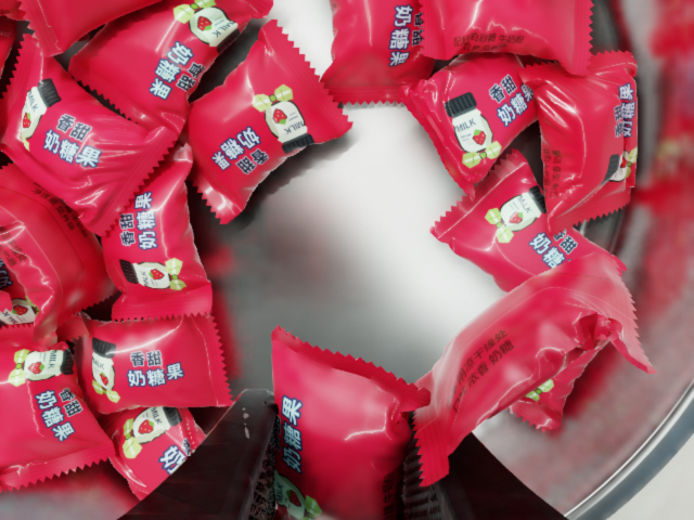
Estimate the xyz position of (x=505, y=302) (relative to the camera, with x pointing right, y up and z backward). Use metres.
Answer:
(0.024, -0.007, -0.098)

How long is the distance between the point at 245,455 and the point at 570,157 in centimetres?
10.6

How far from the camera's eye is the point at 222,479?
0.281ft

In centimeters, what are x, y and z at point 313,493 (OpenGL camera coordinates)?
(-0.6, -4.0, -10.9)

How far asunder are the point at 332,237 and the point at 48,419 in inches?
3.37

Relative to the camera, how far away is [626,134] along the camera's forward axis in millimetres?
157

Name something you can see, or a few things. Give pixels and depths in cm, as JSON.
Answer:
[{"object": "red candy", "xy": [320, 459], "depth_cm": 10.5}]

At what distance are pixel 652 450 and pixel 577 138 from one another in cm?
7.9

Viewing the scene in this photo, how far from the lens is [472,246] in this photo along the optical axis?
16.5 cm

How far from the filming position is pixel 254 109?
0.476ft

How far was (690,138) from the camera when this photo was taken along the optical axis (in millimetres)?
154

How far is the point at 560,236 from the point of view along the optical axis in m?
0.162

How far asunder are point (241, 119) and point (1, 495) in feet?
0.368

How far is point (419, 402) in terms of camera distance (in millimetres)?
100

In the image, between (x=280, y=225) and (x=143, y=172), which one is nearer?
(x=143, y=172)

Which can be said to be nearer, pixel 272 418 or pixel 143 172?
pixel 272 418

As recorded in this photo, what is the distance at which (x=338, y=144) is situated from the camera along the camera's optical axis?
16.5cm

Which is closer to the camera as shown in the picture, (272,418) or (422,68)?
(272,418)
